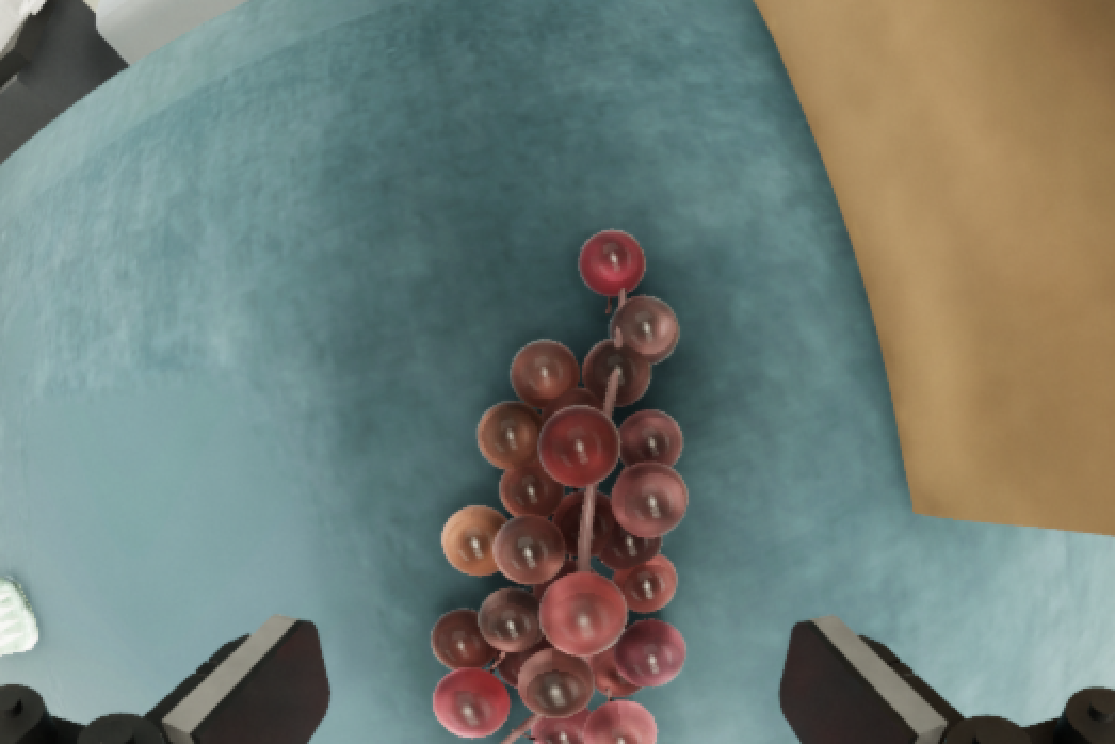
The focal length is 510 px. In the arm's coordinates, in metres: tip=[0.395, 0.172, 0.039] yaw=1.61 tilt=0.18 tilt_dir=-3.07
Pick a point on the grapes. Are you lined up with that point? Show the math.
Grapes: pixel (542, 453)
Where the gripper would land: (554, 634)
Offset right in the picture ≈ -0.002 m
Offset up in the picture ≈ 0.039 m
Picture right, in the arm's axes = (cos(yaw), sin(yaw)) = (cos(1.61), sin(1.61)) = (-0.039, 0.999)
Picture up, in the arm's axes = (-sin(yaw), cos(yaw)) = (-0.999, -0.039)
Move = offset right × picture right + offset up × picture up = -0.002 × (-0.039, 0.999) + 0.039 × (-0.999, -0.039) = (-0.039, -0.004) m
Goal = tip + move = (0.395, 0.172) + (-0.039, -0.004) = (0.356, 0.168) m
Distance to move = √((-0.039)² + (-0.004)²) = 0.039 m
Lined up (within 0.02 m)? 0.039 ≥ 0.02, so no
